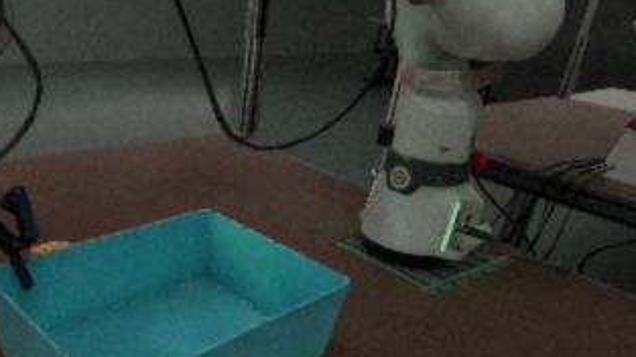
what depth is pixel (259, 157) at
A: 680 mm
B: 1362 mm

B

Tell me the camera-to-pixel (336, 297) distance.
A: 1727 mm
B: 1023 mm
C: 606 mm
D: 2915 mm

C

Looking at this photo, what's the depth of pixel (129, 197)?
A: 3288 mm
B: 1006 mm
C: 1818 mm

B

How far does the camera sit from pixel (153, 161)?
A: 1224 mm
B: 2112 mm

A

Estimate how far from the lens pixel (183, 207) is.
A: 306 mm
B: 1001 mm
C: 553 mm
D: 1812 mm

B

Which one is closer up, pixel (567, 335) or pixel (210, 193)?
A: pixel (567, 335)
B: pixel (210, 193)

A

